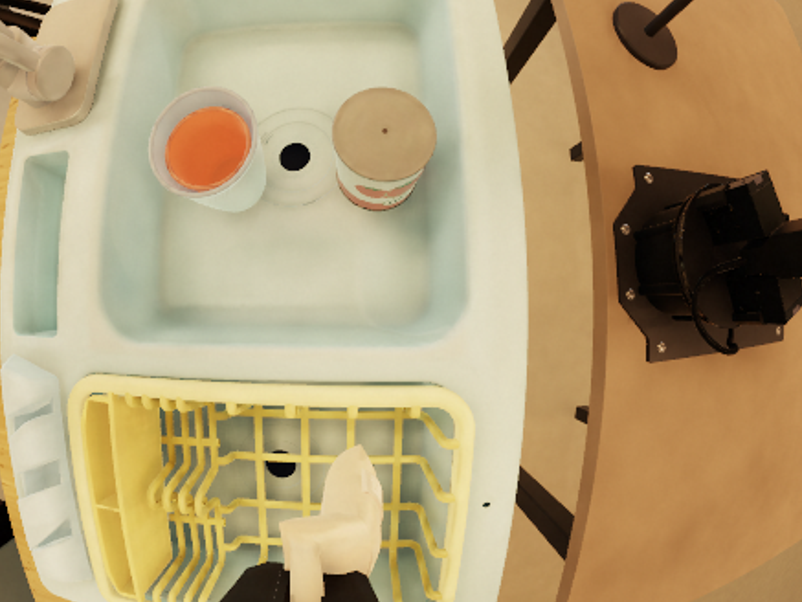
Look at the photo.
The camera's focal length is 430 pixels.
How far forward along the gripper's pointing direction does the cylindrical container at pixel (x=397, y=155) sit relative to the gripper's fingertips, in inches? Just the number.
2.3

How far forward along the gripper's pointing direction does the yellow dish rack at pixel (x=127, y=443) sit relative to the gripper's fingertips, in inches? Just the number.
2.5

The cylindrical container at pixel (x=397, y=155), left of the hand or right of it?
right

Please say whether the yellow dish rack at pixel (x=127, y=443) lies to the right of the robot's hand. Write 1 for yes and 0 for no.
0

